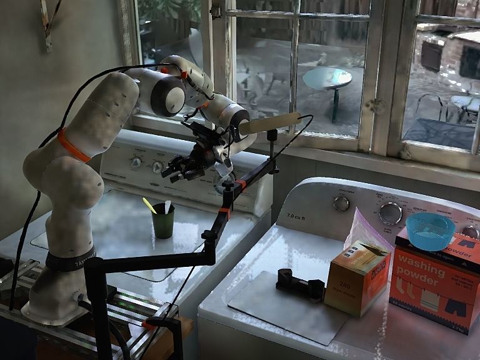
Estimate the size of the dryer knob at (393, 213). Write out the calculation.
True size ≈ 7.1 cm
Edges: (379, 213), (403, 213)
Size in pixels = 403 - 379 = 24 px
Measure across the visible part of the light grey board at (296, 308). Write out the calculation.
True size ≈ 29.4 cm
Edges: (244, 287), (341, 327)
Size in pixels = sqrt((341 - 244)^2 + (327 - 287)^2) = 105 px
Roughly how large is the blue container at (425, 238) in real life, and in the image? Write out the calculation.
True size ≈ 11.7 cm
Edges: (407, 231), (454, 231)
Size in pixels = 454 - 407 = 47 px
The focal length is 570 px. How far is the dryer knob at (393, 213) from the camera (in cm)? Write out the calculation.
Distance = focal length * true size / size in pixels = 570 * 7.1 / 24 = 168.6 cm
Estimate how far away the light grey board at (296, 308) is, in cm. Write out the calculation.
Distance = focal length * true size / size in pixels = 570 * 29.4 / 105 = 159.6 cm
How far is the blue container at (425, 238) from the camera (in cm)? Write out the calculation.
Distance = focal length * true size / size in pixels = 570 * 11.7 / 47 = 141.9 cm
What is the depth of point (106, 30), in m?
2.218
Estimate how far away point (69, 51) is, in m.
2.061
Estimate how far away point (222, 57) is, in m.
2.040
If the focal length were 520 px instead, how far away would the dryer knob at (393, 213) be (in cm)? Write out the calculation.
Distance = focal length * true size / size in pixels = 520 * 7.1 / 24 = 153.8 cm
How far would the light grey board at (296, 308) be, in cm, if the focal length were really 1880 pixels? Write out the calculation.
Distance = focal length * true size / size in pixels = 1880 * 29.4 / 105 = 526.4 cm
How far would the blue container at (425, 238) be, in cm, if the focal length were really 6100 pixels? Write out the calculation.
Distance = focal length * true size / size in pixels = 6100 * 11.7 / 47 = 1518.5 cm
